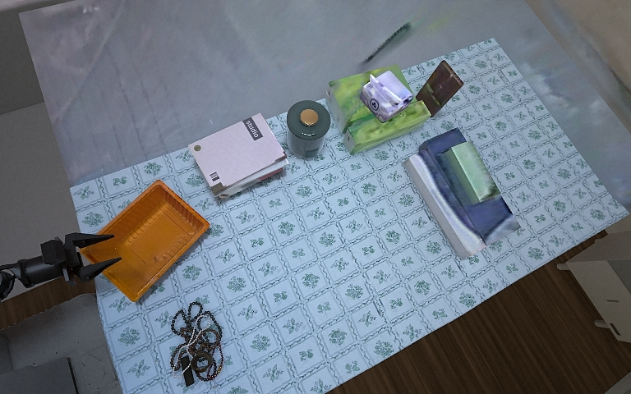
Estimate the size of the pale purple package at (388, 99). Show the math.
Actual size ≈ 14.1 cm
Opposite edges: (369, 79), (400, 112)
Size in pixels = √((400 − 369)² + (112 − 79)²) = 45 px
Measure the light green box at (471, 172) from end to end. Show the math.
Actual size ≈ 19.1 cm
Opposite edges: (457, 145), (486, 199)
Size in pixels = √((486 − 457)² + (199 − 145)²) = 61 px
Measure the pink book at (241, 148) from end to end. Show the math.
Actual size ≈ 23.2 cm
Opposite edges: (201, 169), (272, 133)
Size in pixels = √((272 − 201)² + (169 − 133)²) = 80 px
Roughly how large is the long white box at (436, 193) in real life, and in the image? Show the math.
Actual size ≈ 35.8 cm
Opposite edges: (413, 154), (473, 254)
Size in pixels = √((473 − 413)² + (254 − 154)²) = 117 px
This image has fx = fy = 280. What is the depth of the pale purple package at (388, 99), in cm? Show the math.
Distance = focal length × actual size ÷ size in pixels = 280 × 14.1 ÷ 45 = 87.7 cm
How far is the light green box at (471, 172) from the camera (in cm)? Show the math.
Distance = focal length × actual size ÷ size in pixels = 280 × 19.1 ÷ 61 = 87.7 cm
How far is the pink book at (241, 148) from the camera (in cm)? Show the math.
Distance = focal length × actual size ÷ size in pixels = 280 × 23.2 ÷ 80 = 81.2 cm
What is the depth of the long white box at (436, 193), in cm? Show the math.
Distance = focal length × actual size ÷ size in pixels = 280 × 35.8 ÷ 117 = 85.7 cm
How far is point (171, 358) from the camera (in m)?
0.744
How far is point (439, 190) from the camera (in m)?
0.896
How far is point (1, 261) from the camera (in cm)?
117.2
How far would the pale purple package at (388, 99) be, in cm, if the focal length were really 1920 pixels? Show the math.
Distance = focal length × actual size ÷ size in pixels = 1920 × 14.1 ÷ 45 = 601.6 cm
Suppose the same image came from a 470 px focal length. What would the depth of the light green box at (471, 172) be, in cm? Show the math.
Distance = focal length × actual size ÷ size in pixels = 470 × 19.1 ÷ 61 = 147.2 cm
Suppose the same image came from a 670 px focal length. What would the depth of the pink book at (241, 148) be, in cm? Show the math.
Distance = focal length × actual size ÷ size in pixels = 670 × 23.2 ÷ 80 = 194.3 cm
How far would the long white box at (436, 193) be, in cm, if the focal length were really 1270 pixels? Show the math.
Distance = focal length × actual size ÷ size in pixels = 1270 × 35.8 ÷ 117 = 388.6 cm
